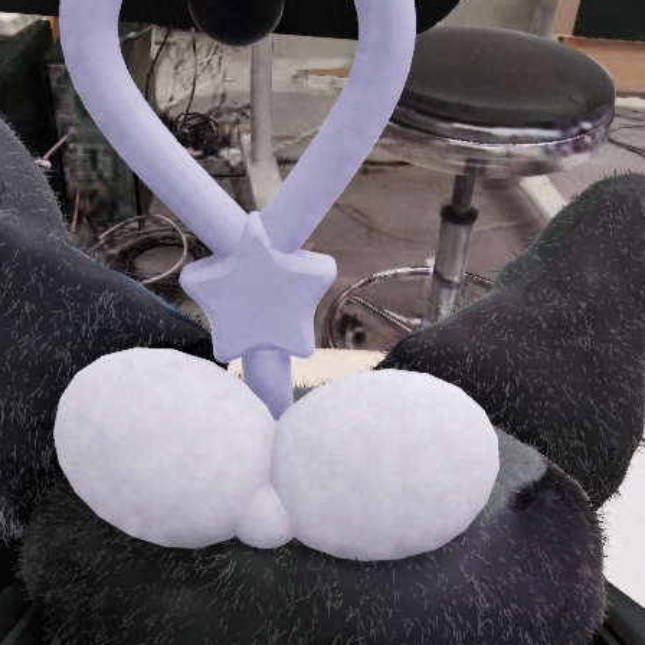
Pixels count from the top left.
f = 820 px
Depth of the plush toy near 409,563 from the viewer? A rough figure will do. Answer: Judging by eye, the plush toy near 409,563 is 7 cm from the camera.
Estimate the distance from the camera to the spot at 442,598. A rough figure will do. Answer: Seen from the camera, the spot at 442,598 lies at a depth of 7 cm.
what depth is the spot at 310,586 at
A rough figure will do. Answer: The range from the camera to the spot at 310,586 is 7 cm.
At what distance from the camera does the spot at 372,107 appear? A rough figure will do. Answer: The estimated depth of the spot at 372,107 from the camera is 6 cm.
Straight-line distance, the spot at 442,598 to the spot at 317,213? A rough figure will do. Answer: The real-world distance between the spot at 442,598 and the spot at 317,213 is approximately 3 cm.
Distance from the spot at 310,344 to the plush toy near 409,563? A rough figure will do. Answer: Taking depth into account, the plush toy near 409,563 and the spot at 310,344 are 2 cm apart.
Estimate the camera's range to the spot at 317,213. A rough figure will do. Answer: The depth at the spot at 317,213 is 7 cm.
